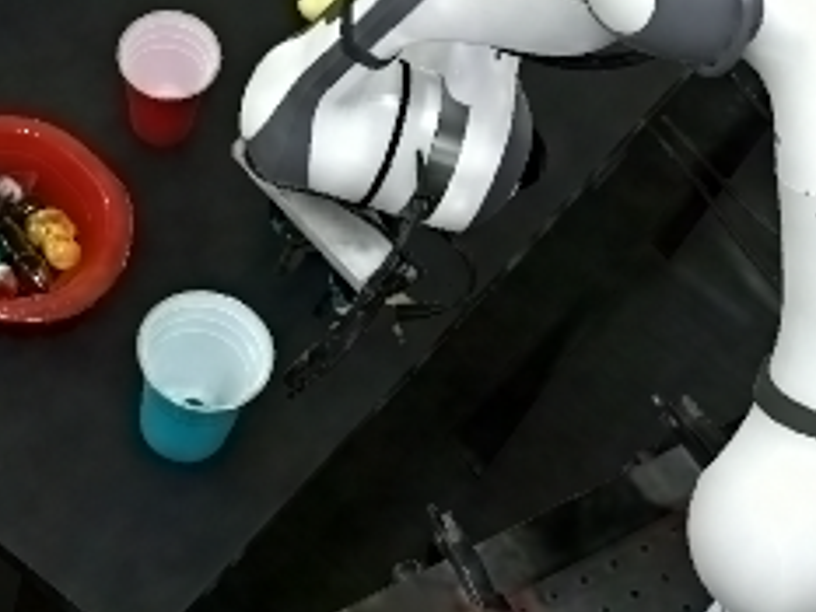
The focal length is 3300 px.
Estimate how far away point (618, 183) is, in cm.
347.3
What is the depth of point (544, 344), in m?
3.36
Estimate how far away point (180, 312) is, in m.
2.37
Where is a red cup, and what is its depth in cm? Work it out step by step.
Location: (166, 68)
Edges: (169, 11), (169, 146)
Size in pixels = 146 - 11 = 135 px
Physical size ~ 10.8 cm
Distance from the camera = focal length * physical size / size in pixels = 3300 * 10.8 / 135 = 264.0 cm
